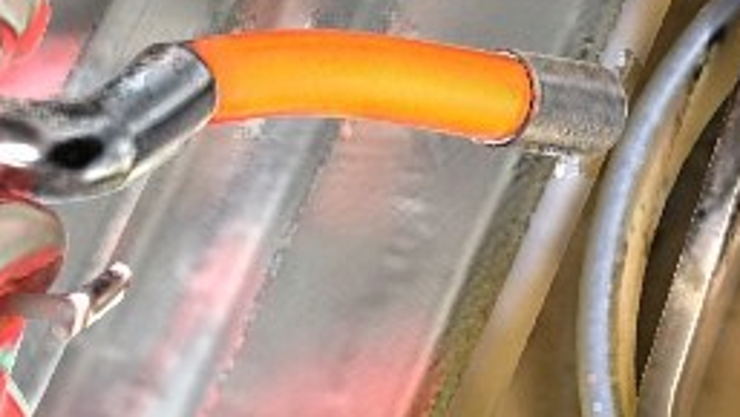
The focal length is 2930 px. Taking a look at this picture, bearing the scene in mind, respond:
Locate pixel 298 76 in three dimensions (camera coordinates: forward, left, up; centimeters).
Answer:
(64.3, 1.6, 2.9)

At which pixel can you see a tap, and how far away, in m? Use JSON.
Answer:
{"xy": [87, 130], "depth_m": 0.582}

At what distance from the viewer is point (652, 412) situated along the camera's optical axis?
870 millimetres

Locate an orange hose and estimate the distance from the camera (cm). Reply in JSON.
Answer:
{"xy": [323, 87], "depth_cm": 65.0}

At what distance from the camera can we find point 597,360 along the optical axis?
862 mm

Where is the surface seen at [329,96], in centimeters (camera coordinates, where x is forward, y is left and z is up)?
(65.4, 0.9, 2.5)

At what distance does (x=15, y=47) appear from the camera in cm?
60.4

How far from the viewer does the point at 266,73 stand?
2.080 feet

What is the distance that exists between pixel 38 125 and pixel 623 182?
0.34m

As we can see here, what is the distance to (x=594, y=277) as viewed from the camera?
872 mm

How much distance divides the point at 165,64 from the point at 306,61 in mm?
45

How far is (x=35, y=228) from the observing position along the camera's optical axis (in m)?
0.55

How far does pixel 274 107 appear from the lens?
2.105 feet

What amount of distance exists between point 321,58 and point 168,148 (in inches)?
2.34

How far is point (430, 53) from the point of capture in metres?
0.68
